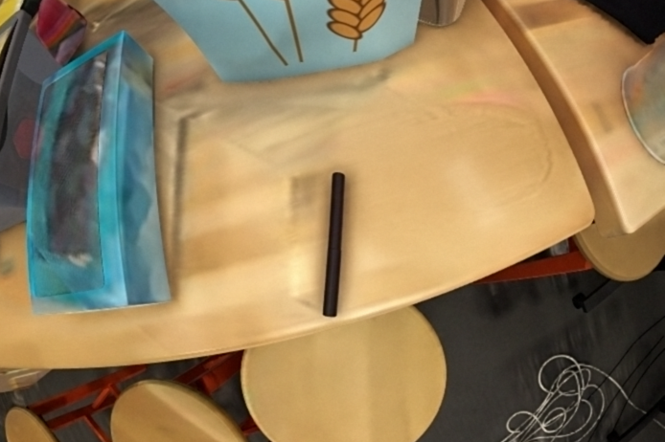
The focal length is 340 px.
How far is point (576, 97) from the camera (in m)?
0.19
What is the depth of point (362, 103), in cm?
22.5
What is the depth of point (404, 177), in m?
0.21
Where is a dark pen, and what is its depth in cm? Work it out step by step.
Pixel: (333, 232)
Opposite edges: (329, 316), (339, 172)
Span in the image = √((339 − 329)² + (316 − 172)²) = 144 px
Real span ≈ 8.7 cm
Distance = focal length × real span ÷ span in the image = 340 × 8.7 ÷ 144 = 20.5 cm
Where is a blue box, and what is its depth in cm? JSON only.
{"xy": [100, 93], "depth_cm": 22.0}
